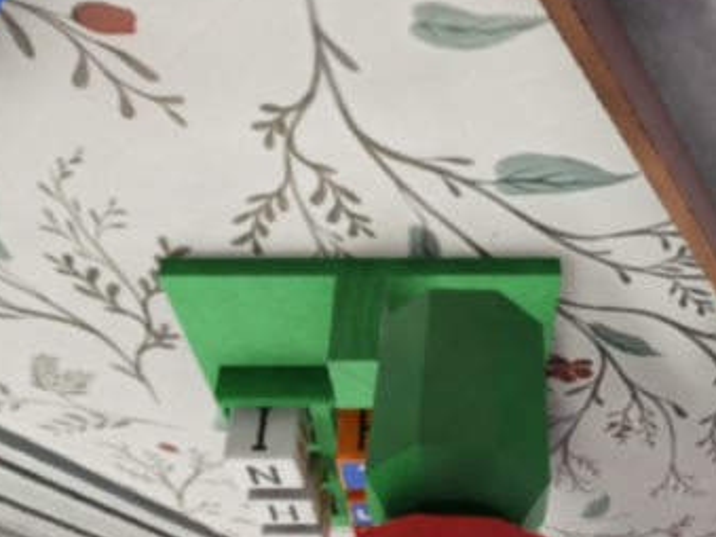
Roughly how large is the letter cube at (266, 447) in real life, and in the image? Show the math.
Actual span ≈ 2.4 cm
Edges: (224, 447), (308, 447)
Apparent span = 308 - 224 = 84 px
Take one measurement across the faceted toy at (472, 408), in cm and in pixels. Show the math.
Actual span ≈ 2.2 cm
Edges: (374, 403), (546, 412)
Apparent span = sqrt((546 - 374)^2 + (412 - 403)^2) = 172 px
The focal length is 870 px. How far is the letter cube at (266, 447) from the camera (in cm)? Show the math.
Depth = focal length * actual span / apparent span = 870 * 2.4 / 84 = 24.9 cm
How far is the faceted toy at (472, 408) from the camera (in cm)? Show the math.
Depth = focal length * actual span / apparent span = 870 * 2.2 / 172 = 11.1 cm
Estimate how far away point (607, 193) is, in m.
0.201
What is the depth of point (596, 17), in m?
0.135
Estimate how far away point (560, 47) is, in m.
0.167
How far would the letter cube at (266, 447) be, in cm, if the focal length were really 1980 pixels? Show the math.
Depth = focal length * actual span / apparent span = 1980 * 2.4 / 84 = 56.6 cm
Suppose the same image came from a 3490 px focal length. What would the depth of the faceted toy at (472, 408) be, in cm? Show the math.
Depth = focal length * actual span / apparent span = 3490 * 2.2 / 172 = 44.6 cm
